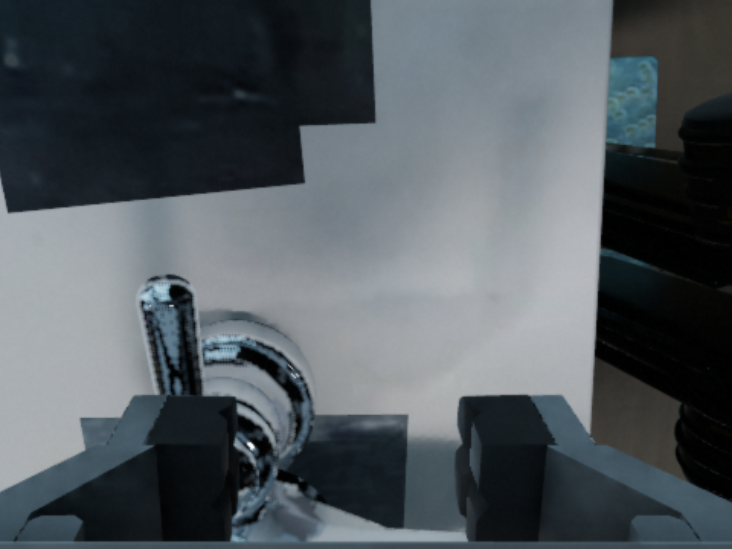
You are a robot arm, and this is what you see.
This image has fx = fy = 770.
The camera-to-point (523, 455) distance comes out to 99 mm.
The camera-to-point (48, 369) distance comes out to 270 mm.
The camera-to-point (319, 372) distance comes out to 274 mm.
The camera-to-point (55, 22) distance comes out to 235 mm.
